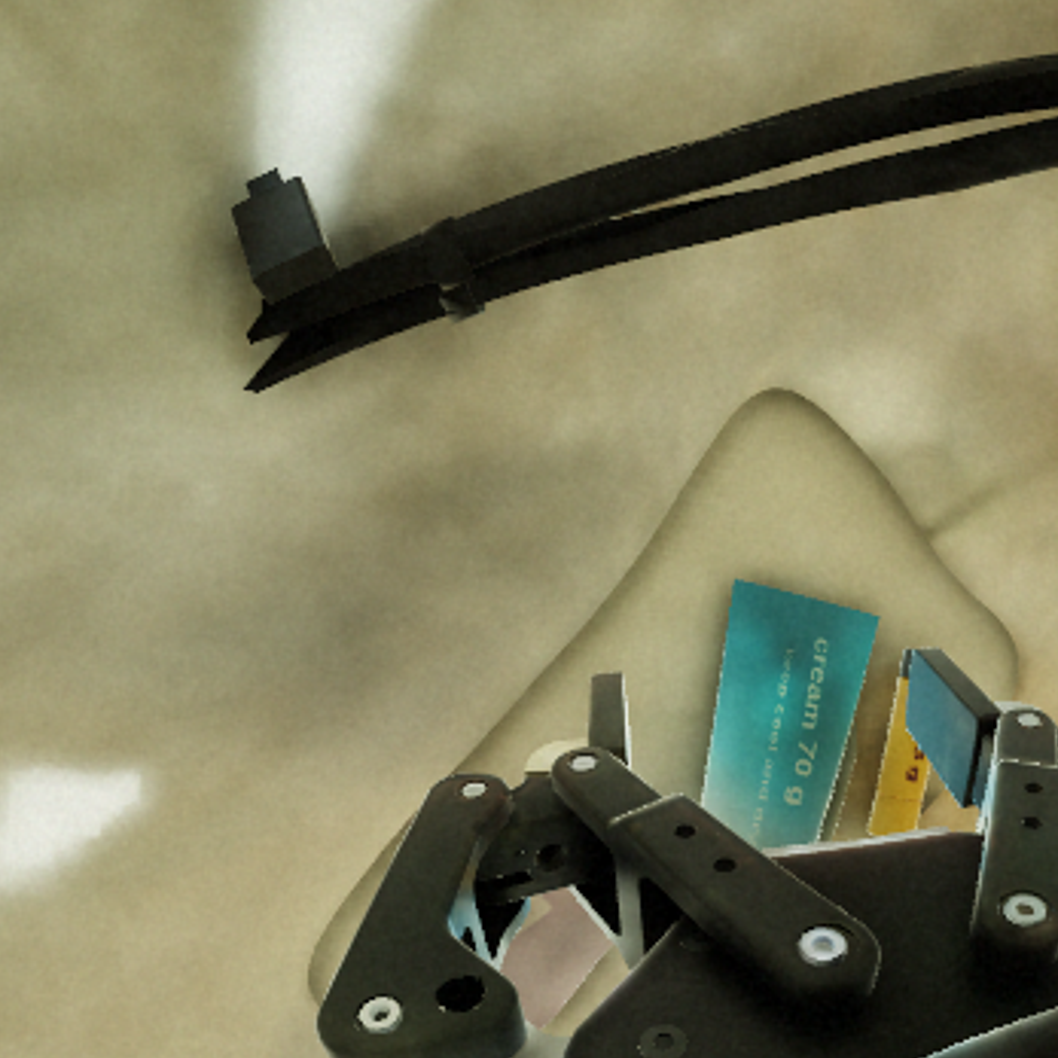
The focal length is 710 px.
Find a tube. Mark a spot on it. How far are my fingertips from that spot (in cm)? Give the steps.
Where the fingertips would meet: at (766, 685), depth ≈ 17.0 cm
Tube: at (800, 660), depth ≈ 21.1 cm
Forward = object depth - fingertip depth = 21.1 - 17.0 = 4.1 cm
Right of the fingertips ≈ 1.9 cm
Down from the fingertips ≈ -0.5 cm
Distance = sqrt(forward^2 + right^2 + down^2) = sqrt(4.1^2 + 1.9^2 + (-0.5)^2) = 4.5 cm
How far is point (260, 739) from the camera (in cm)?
11.5
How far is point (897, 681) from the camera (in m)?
0.22
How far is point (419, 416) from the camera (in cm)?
9.6
